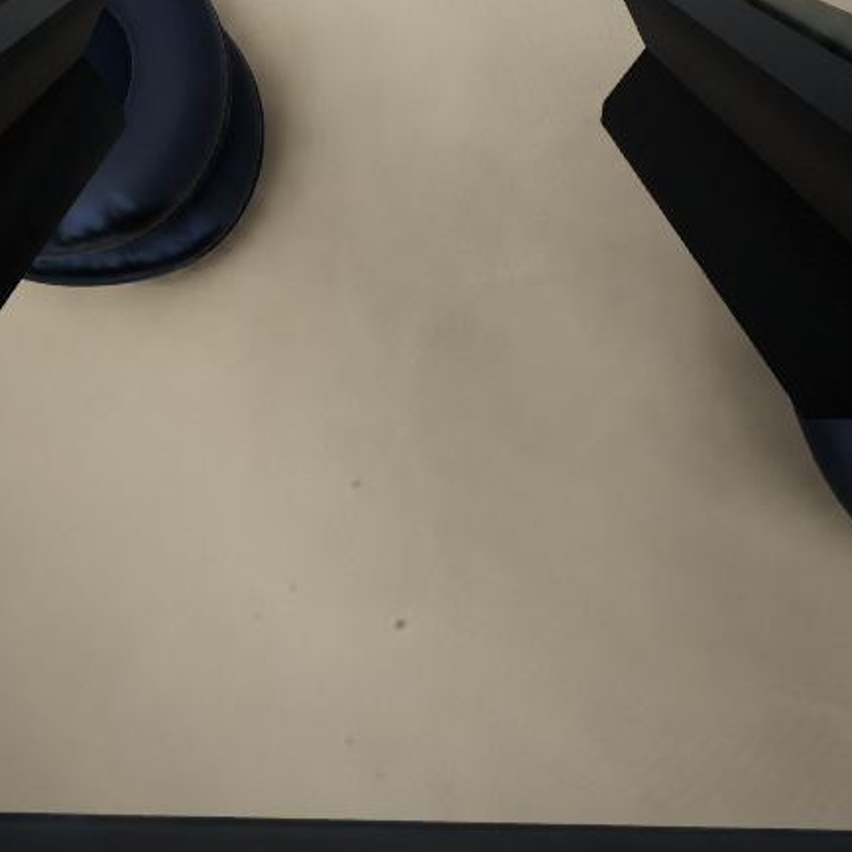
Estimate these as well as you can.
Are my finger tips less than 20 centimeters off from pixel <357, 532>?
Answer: Yes.
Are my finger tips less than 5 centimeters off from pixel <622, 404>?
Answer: No.
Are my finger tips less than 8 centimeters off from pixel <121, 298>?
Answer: No.
